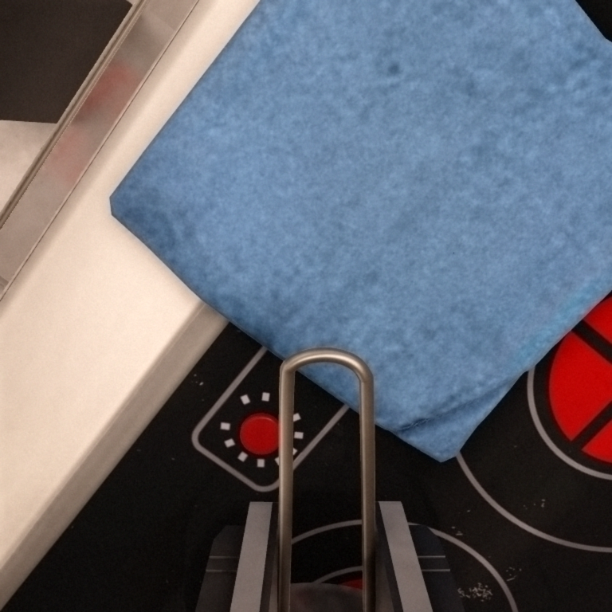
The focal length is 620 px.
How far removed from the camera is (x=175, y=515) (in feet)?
0.58

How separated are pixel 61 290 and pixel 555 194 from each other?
0.13m

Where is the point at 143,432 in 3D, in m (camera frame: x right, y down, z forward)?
(-0.045, 0.035, 0.172)

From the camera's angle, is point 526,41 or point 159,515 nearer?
point 526,41

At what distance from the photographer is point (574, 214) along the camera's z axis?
0.15 meters

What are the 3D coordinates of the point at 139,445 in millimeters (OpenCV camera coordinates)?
(-47, 39, 173)

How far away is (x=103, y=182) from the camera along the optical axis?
158 millimetres

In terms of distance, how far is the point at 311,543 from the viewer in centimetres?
18.0

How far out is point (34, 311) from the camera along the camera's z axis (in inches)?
6.56

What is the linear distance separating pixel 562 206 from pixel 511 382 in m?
0.05

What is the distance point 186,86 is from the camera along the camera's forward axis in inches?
5.96

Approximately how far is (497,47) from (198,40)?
7.0 centimetres

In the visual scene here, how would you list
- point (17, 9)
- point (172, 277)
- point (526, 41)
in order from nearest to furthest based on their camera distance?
point (526, 41), point (172, 277), point (17, 9)

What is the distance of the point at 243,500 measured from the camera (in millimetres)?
177

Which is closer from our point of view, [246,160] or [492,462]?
[246,160]

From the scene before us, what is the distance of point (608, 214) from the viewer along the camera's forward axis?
0.490 feet

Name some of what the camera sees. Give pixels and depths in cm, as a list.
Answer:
- silver pot [353, 601]: 15.1 cm

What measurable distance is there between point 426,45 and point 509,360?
79mm
